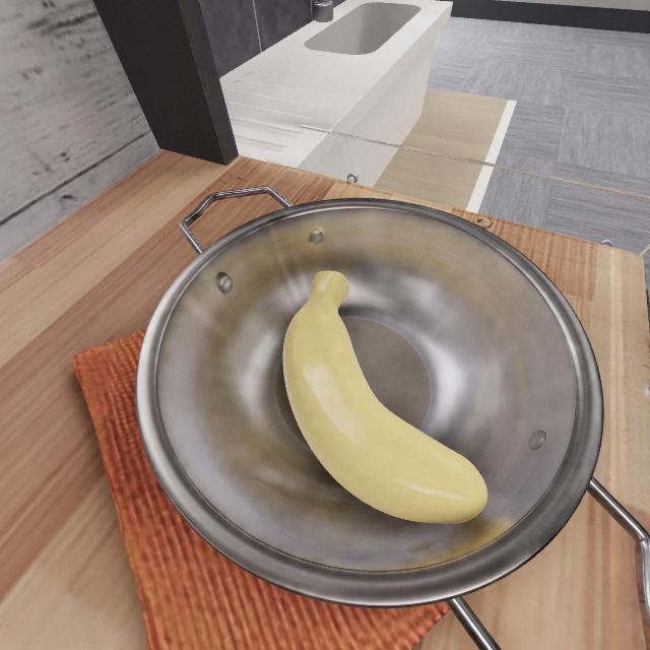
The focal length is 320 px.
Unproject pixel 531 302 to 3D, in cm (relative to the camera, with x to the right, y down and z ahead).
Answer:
(5.1, -0.6, 7.9)

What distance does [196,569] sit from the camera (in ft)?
0.237

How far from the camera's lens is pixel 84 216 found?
15.9 centimetres

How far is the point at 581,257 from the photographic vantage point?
13.3 cm

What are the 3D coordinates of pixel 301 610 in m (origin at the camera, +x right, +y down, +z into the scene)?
(-0.005, 0.061, 0.068)

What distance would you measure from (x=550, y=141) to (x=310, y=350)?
1741 millimetres

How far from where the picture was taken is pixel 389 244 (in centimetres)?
10.5

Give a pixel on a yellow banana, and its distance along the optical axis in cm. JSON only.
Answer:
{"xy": [327, 375], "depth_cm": 7.4}

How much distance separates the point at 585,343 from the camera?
0.068 metres

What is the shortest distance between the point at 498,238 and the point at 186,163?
0.574 ft

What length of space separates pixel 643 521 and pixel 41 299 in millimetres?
211

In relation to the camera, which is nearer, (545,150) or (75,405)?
(75,405)

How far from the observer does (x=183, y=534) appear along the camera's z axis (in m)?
0.076

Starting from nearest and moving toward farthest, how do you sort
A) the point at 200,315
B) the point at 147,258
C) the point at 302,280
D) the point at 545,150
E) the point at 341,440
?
the point at 341,440, the point at 200,315, the point at 302,280, the point at 147,258, the point at 545,150

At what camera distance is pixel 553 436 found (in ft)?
0.206

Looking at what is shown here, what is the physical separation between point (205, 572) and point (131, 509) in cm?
2.5

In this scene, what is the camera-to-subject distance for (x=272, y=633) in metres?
0.066

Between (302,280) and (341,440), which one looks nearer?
(341,440)
